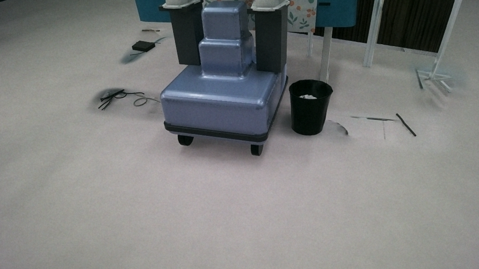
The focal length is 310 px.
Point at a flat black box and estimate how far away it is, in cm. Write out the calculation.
Location: (141, 45)
Opposite edges: (133, 44), (152, 48)
Size in pixels = sqrt((152 - 133)^2 + (48 - 44)^2) = 19 px
Physical size ≈ 21.8 cm
Depth = focal length * physical size / size in pixels = 310 * 21.8 / 19 = 355.7 cm
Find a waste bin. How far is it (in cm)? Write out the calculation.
Location: (309, 114)
Opposite edges: (310, 79), (310, 135)
Size in pixels = 135 - 79 = 56 px
Physical size ≈ 34.9 cm
Depth = focal length * physical size / size in pixels = 310 * 34.9 / 56 = 193.2 cm
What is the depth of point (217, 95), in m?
1.557
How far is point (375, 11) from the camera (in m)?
2.358
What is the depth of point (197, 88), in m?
1.631
